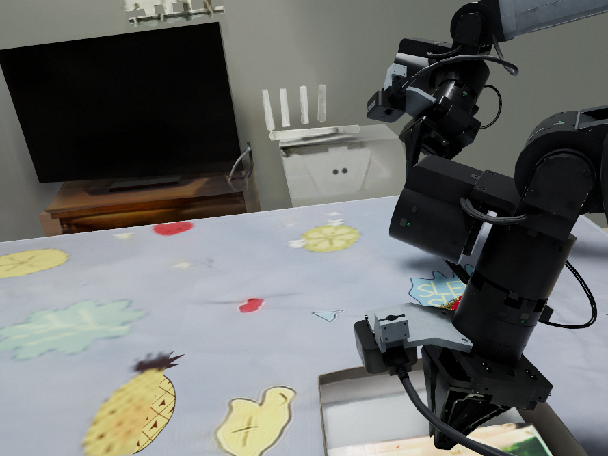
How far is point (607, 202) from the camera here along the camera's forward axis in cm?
28.5

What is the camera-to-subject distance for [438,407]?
15.30 inches

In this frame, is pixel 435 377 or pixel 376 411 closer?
pixel 435 377

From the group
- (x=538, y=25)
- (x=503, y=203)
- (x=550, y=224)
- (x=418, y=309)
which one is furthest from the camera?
(x=538, y=25)

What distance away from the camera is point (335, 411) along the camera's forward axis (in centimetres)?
47.8

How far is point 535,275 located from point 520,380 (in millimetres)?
76

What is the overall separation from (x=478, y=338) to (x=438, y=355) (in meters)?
0.038

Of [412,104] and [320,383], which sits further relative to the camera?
[412,104]

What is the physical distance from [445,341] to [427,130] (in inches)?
13.84

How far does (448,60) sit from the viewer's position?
1.755 ft

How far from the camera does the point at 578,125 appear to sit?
29.4 centimetres

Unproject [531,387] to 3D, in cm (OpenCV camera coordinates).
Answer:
(16.2, 11.4, 34.2)

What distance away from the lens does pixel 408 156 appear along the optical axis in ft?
2.078

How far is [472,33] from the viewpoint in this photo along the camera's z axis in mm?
607

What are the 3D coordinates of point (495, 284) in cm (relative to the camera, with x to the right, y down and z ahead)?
(14.2, 4.2, 35.7)

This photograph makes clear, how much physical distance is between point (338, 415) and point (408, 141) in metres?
0.358

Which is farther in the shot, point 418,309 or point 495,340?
point 418,309

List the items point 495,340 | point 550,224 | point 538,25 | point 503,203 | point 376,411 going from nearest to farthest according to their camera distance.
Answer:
point 550,224 → point 503,203 → point 495,340 → point 376,411 → point 538,25

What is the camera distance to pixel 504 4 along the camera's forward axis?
59.1cm

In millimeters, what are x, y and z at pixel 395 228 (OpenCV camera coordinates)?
(72, 0, 378)

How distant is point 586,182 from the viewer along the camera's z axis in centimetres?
28.2

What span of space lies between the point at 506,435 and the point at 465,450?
0.042 meters

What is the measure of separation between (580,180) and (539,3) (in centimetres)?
39.8
